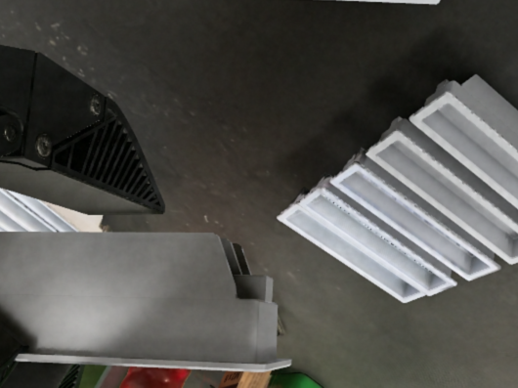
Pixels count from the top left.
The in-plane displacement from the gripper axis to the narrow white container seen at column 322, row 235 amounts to 2 cm to the right and 6 cm up.
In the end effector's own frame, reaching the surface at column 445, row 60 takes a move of 12 cm to the right, 15 cm up and 16 cm forward.
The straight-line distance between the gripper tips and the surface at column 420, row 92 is 25 cm.
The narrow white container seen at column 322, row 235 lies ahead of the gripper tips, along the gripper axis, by 29 cm.
